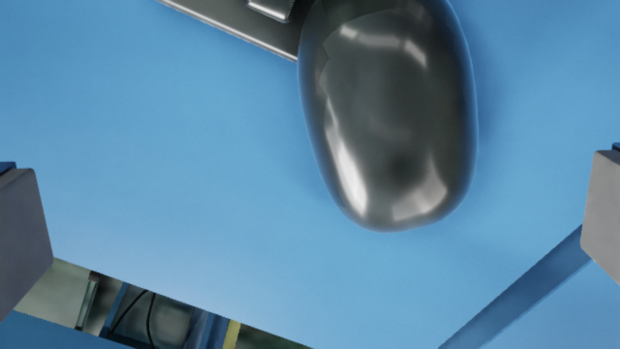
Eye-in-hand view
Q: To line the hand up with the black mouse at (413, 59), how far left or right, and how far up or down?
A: Right: 28 mm, up: 14 mm
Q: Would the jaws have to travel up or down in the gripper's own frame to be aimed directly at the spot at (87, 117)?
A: Down
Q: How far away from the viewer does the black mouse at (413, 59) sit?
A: 152 mm
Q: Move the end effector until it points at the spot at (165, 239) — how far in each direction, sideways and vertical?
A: Left: 72 mm, down: 88 mm
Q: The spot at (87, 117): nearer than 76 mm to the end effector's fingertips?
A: No
